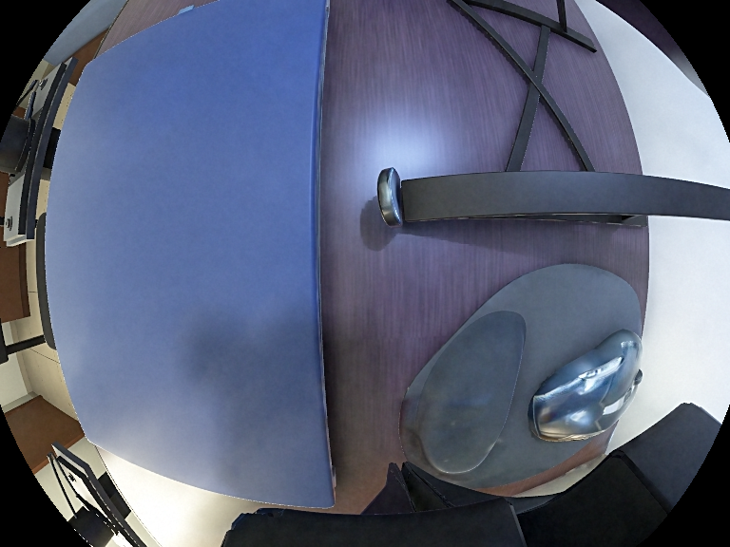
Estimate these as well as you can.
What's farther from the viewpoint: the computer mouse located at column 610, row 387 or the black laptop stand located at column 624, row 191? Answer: computer mouse
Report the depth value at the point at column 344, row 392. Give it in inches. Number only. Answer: 5.4
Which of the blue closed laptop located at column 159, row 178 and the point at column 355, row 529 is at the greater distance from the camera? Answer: blue closed laptop located at column 159, row 178
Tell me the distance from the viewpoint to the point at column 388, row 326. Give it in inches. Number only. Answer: 5.3
